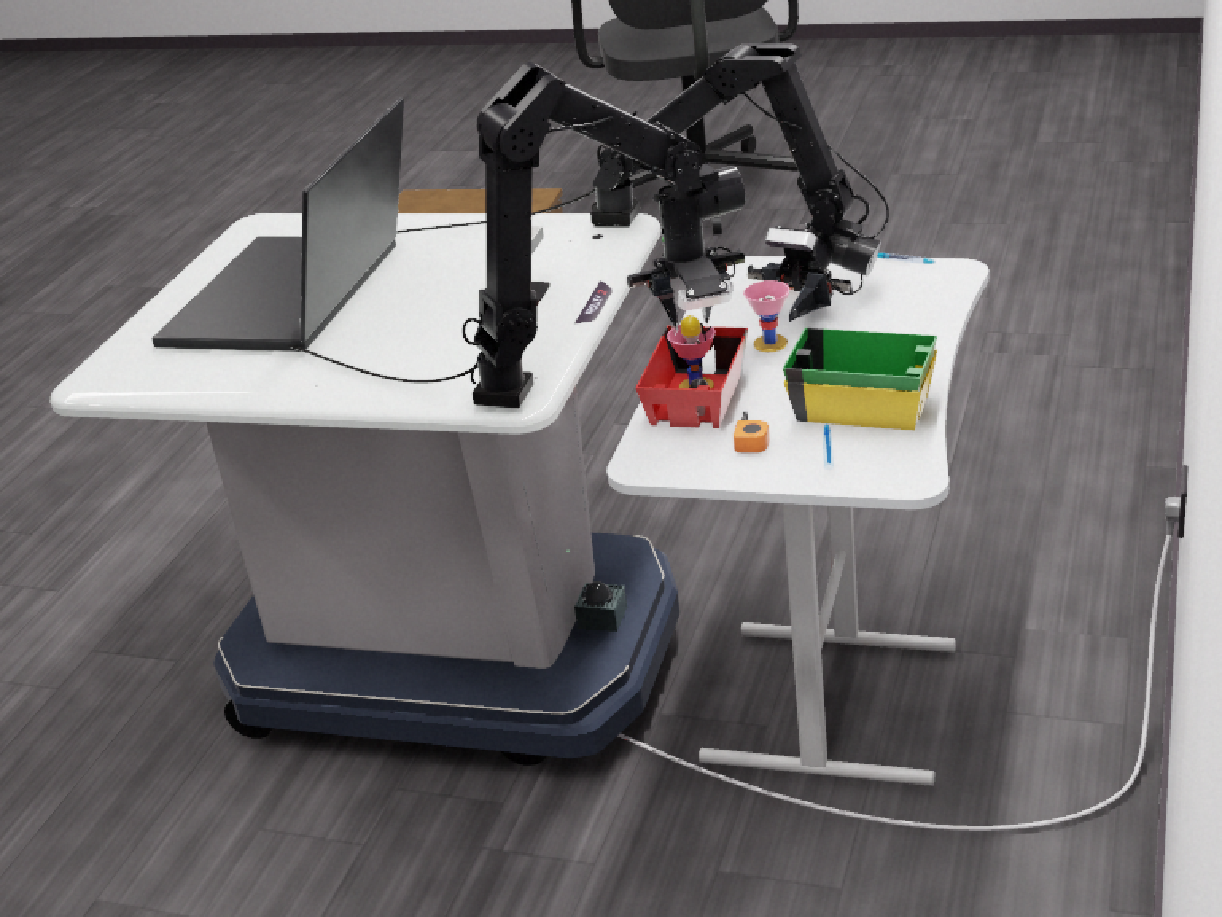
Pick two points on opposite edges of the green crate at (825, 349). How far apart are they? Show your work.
Actual size: about 19.5 cm
Opposite edges: (791, 354), (930, 363)
Apparent size = sqrt((930 - 791)^2 + (363 - 354)^2) = 139 px
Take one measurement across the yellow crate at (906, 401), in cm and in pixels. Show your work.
Actual size: about 18.7 cm
Opposite edges: (795, 416), (928, 389)
Apparent size = sqrt((928 - 795)^2 + (416 - 389)^2) = 136 px
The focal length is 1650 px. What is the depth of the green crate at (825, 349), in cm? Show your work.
Distance from the camera = focal length * actual size / apparent size = 1650 * 19.5 / 139 = 231.5 cm
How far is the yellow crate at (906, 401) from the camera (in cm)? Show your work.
Distance from the camera = focal length * actual size / apparent size = 1650 * 18.7 / 136 = 226.9 cm
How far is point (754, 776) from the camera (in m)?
2.677
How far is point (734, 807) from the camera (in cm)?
262.0
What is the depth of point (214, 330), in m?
2.538
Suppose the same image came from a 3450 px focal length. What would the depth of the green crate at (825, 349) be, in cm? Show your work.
Distance from the camera = focal length * actual size / apparent size = 3450 * 19.5 / 139 = 484.0 cm
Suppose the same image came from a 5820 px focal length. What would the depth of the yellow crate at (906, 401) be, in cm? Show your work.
Distance from the camera = focal length * actual size / apparent size = 5820 * 18.7 / 136 = 800.2 cm
